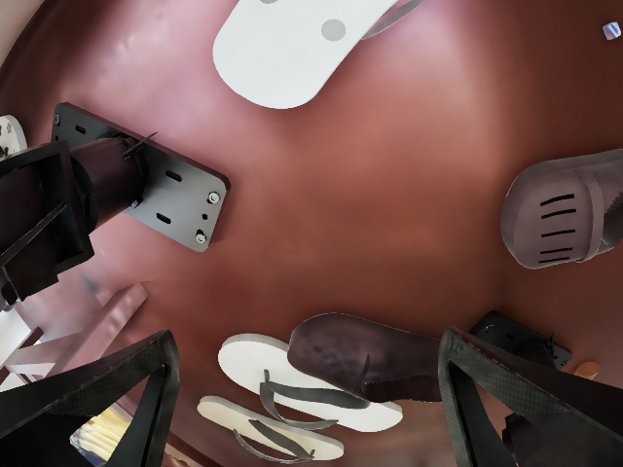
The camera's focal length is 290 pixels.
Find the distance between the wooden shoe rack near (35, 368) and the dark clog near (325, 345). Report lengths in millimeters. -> Around 354 millimetres, point to point.
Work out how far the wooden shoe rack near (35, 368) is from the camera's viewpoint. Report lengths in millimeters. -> 218 millimetres.
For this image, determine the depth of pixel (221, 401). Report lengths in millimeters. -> It's roughly 361 millimetres from the lens.
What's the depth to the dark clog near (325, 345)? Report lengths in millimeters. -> It's 236 millimetres away.
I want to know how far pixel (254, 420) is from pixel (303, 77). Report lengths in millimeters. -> Somewhere around 428 millimetres.
